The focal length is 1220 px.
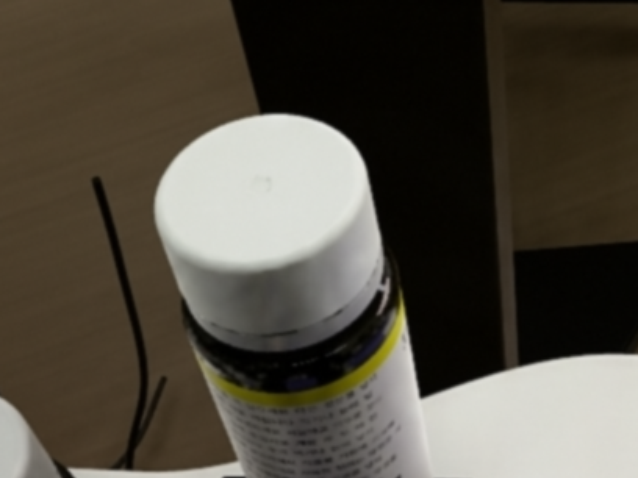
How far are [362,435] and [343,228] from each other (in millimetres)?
30

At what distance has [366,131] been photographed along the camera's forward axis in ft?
1.469

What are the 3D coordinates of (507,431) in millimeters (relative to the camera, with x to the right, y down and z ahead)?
(34, 35, 218)

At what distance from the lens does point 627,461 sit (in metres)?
0.211

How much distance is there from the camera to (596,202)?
4.006 ft

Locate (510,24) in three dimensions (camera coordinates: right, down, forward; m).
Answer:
(0.223, -0.249, 1.418)

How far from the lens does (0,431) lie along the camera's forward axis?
5.43 inches

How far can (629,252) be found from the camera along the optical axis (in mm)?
1125

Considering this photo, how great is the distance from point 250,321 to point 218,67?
1347 millimetres

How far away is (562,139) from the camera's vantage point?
128.5 centimetres

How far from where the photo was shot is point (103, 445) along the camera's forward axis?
1.122 m

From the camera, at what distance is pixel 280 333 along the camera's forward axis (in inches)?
4.77

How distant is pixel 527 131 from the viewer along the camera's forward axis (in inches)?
51.19

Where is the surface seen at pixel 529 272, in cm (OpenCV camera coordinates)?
(19.6, 3.1, 112.8)
